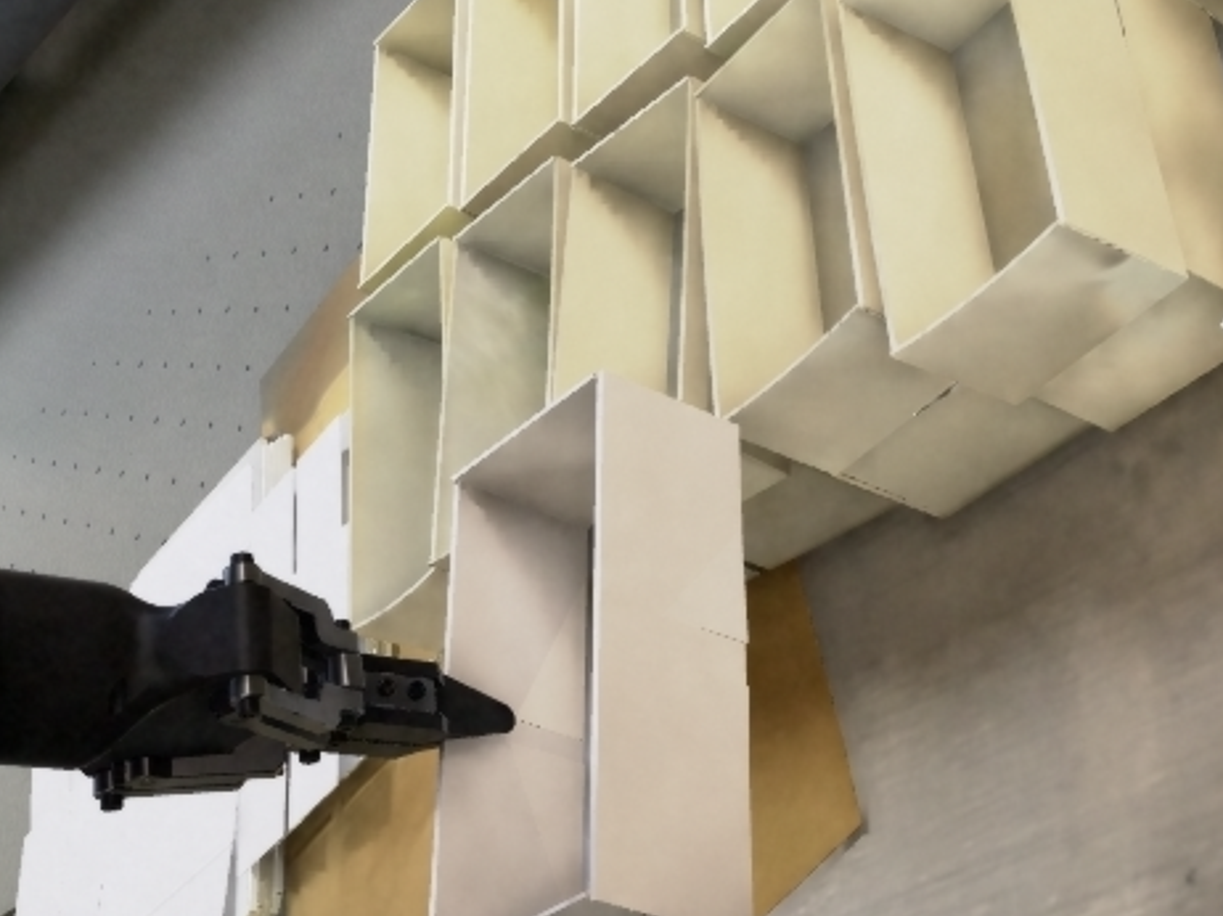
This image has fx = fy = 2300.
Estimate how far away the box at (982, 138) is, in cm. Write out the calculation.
Actual span ~ 9.4 cm
Edges: (860, 171), (1140, 96)
Span in the image = sqrt((1140 - 860)**2 + (171 - 96)**2) = 290 px
Distance from the camera = focal length * actual span / span in the image = 2300 * 9.4 / 290 = 74.6 cm
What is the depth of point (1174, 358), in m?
0.736
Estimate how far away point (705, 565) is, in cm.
65.9
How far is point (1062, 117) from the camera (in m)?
0.696
